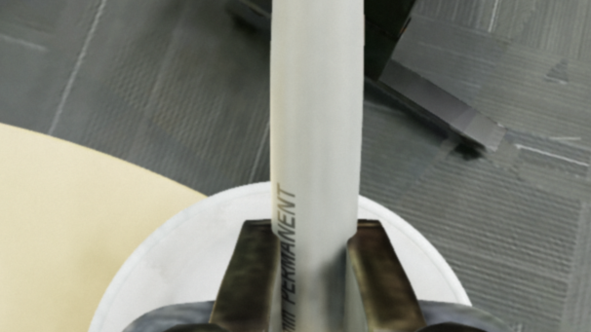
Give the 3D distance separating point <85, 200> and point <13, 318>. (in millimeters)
That's roughly 64 millimetres.
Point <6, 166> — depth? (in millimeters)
Somewhere near 229 millimetres.
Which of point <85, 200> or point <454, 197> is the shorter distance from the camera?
Looks like point <85, 200>.
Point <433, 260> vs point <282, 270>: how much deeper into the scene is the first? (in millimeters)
My estimate is 56 millimetres.
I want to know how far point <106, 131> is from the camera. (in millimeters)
Maybe 977 millimetres.
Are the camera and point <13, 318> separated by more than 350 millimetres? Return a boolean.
false
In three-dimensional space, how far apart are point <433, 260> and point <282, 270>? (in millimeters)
Around 71 millimetres.
